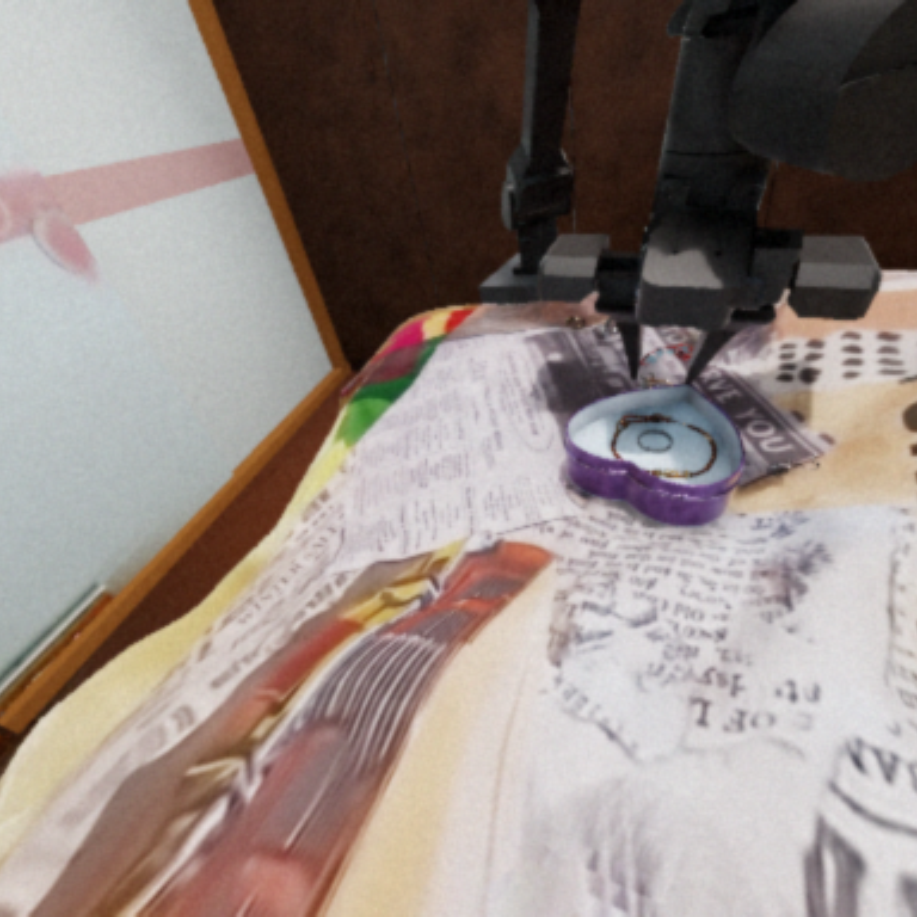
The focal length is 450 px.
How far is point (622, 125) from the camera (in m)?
1.171
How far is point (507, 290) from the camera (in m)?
0.655
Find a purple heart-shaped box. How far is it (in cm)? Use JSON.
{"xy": [631, 488], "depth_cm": 28.2}
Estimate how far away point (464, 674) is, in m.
0.215
